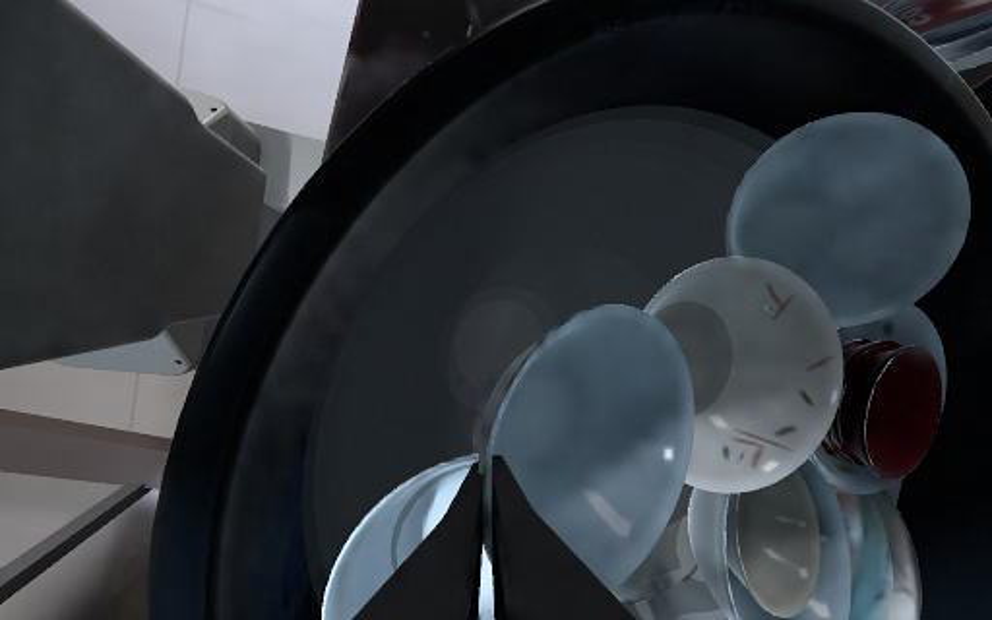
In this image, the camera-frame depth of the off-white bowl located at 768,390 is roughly 23.9 centimeters.
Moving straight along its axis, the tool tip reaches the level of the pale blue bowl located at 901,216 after 14.8 centimeters.
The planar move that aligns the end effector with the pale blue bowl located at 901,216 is 29.2 centimeters right and 8.0 centimeters up.
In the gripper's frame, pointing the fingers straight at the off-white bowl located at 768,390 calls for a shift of 20.6 centimeters right and 4.3 centimeters down.
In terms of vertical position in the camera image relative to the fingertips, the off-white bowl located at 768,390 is further up.
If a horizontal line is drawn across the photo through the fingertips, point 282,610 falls below it.
